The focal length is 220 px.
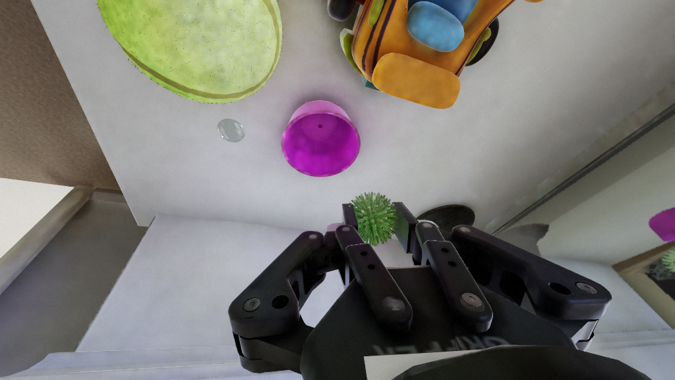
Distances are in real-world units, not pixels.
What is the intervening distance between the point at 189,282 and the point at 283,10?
0.239 metres

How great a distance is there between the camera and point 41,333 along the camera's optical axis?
85.7 cm

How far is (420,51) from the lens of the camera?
11.0cm

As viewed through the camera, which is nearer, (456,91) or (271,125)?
(456,91)

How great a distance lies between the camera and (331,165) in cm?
19.3

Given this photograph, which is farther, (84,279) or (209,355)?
(84,279)

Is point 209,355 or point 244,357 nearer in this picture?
point 244,357

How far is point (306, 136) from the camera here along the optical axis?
195 mm

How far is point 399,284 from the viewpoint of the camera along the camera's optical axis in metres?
0.087

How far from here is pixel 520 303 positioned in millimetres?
98

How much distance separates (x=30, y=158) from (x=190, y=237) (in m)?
1.669

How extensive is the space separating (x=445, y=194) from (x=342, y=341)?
0.810 ft

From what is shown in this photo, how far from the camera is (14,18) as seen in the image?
75.7 cm

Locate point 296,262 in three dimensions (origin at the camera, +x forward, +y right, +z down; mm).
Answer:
(98, -18, 32)

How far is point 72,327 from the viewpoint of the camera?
894 mm

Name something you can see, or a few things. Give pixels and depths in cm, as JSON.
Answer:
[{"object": "glass bead", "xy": [228, 134], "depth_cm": 17.8}, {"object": "green spiky ball", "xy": [374, 214], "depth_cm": 15.2}, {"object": "purple bowl", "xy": [331, 133], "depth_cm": 19.5}]

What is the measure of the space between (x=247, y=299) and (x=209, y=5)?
0.098m

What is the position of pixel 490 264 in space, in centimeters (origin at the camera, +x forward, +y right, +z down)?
(11.5, 7.9, 3.8)
